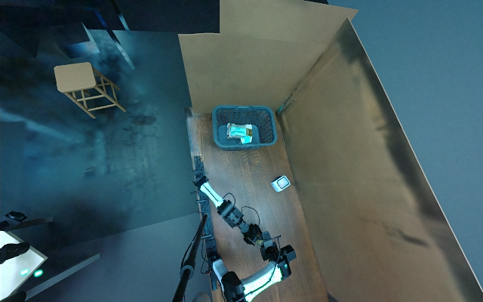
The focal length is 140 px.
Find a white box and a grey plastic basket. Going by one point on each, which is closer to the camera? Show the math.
White box: pixel (278, 185), depth ≈ 113.3 cm
Grey plastic basket: pixel (229, 146), depth ≈ 90.5 cm
Depths: 90.5 < 113.3
Answer: grey plastic basket
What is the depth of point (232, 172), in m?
1.149
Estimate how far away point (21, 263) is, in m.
0.799
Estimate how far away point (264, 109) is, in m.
1.049
